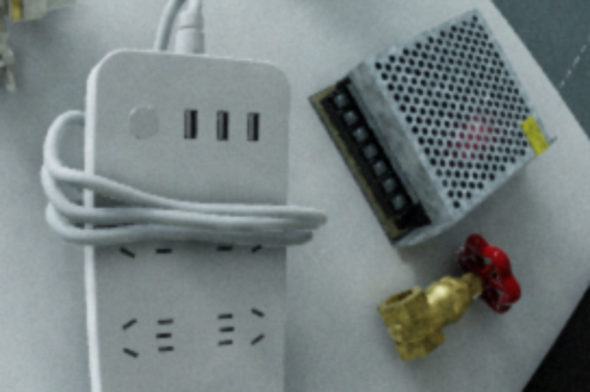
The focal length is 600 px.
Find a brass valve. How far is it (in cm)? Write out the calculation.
Pixel: (419, 332)
Edge pixels: (386, 327), (509, 262)
Size in pixels = √((509 - 386)² + (327 - 262)²) = 139 px
Physical size ≈ 7.7 cm
Distance from the camera = focal length · physical size / size in pixels = 600 · 7.7 / 139 = 33.2 cm
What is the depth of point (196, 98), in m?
0.233
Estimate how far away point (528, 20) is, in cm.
156.9
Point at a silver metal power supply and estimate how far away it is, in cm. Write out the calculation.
Pixel: (439, 131)
Edge pixels: (388, 49), (481, 203)
Size in pixels = √((481 - 388)² + (203 - 49)²) = 180 px
Physical size ≈ 10.0 cm
Distance from the camera = focal length · physical size / size in pixels = 600 · 10.0 / 180 = 33.3 cm
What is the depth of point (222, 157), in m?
0.241
